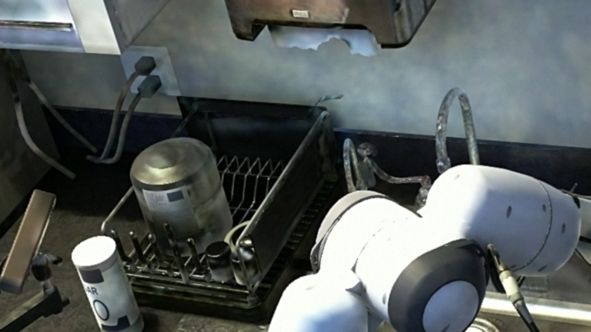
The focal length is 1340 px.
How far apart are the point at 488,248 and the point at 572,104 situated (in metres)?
0.934

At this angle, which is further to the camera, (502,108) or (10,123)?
(10,123)

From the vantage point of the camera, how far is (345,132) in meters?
2.497

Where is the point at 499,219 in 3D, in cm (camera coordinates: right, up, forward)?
(21.5, -5.6, 140.3)

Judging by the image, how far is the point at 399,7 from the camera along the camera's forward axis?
80.15 inches

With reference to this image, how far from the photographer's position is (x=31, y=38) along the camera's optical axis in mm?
2231

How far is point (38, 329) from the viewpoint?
237.1cm

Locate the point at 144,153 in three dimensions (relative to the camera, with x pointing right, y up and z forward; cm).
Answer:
(-26.6, 2.2, 234.6)

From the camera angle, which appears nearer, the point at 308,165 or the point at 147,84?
the point at 308,165

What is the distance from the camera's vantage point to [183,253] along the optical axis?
2.347 meters

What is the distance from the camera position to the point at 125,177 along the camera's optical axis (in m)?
2.708

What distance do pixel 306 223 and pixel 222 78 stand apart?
34.4cm

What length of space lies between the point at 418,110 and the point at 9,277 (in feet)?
2.971

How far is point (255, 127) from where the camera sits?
2.549 metres

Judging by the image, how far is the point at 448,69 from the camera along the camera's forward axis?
2332 mm

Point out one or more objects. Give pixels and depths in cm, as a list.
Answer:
- faucet handle (427, 182): 238.0 cm
- dark cylinder (215, 263): 225.0 cm
- sugar canister (106, 277): 220.8 cm

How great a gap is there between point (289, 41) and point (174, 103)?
50.9cm
